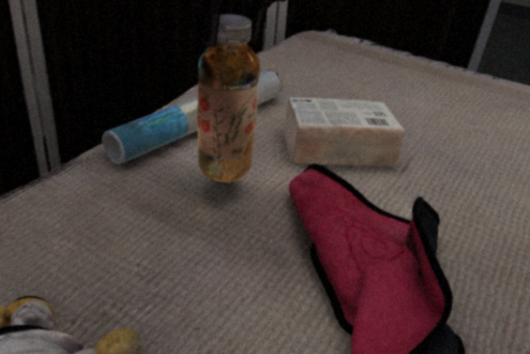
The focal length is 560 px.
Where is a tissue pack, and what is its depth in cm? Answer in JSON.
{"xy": [341, 138], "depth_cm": 70.4}
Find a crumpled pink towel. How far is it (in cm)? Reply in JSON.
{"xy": [363, 265], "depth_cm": 52.4}
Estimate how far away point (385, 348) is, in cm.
44.0
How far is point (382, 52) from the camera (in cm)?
109.3
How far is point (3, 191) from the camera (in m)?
1.032
